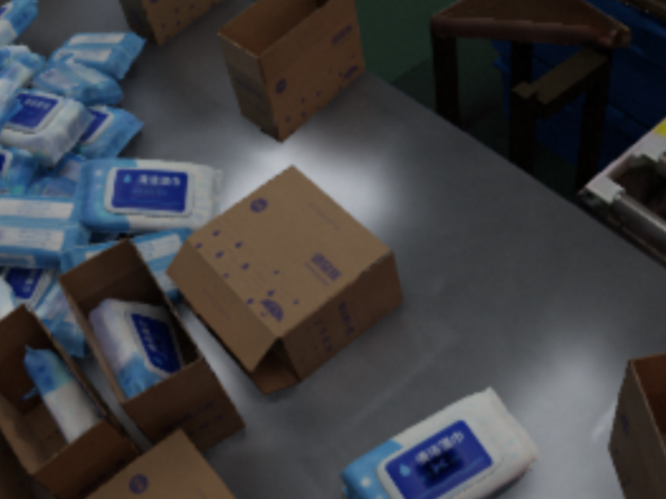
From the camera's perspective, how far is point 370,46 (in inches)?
89.31

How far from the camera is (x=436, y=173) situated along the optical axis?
98.1cm

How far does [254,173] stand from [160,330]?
26.6cm

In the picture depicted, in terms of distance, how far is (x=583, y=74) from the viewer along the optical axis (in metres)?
1.318

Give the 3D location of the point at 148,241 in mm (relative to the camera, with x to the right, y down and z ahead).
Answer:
(-215, -10, 924)

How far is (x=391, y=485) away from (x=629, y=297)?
13.67 inches

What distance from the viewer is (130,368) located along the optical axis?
0.772 metres

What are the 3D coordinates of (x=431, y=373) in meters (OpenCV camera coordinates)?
(0.101, 0.127, 0.818)

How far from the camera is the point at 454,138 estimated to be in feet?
3.322

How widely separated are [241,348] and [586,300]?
1.207 ft

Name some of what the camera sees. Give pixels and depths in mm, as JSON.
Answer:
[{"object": "open brown box", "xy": [183, 409], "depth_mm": 735}, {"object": "blue wipe pack", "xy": [13, 226], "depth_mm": 932}]

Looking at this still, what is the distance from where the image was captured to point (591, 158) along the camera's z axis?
156.3 centimetres

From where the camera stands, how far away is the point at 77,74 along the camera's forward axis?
1151 millimetres

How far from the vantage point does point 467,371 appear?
0.813 meters

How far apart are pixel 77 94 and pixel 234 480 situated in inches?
23.45
